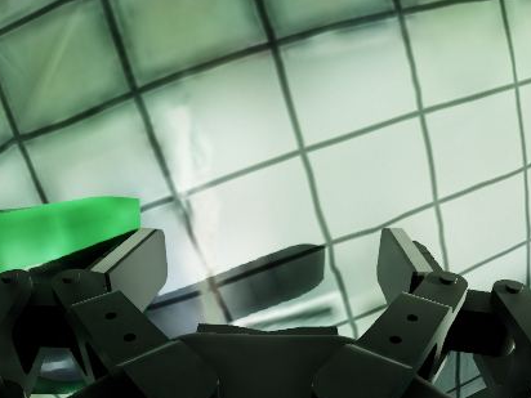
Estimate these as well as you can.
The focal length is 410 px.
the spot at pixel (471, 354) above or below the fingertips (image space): Below.
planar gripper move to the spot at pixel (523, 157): 11.1 centimetres right, then 3.1 centimetres up.
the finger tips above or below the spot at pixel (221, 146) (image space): Below.
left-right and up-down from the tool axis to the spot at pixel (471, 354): 10.3 centimetres right, then 7.4 centimetres down.
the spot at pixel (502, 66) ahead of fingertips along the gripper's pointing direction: 1.4 centimetres.
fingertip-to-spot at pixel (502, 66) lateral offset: 9.4 centimetres right.
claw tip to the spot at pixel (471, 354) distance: 12.7 centimetres.
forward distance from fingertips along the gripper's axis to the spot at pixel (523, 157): 1.7 centimetres.
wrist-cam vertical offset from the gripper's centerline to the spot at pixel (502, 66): 7.0 centimetres up.
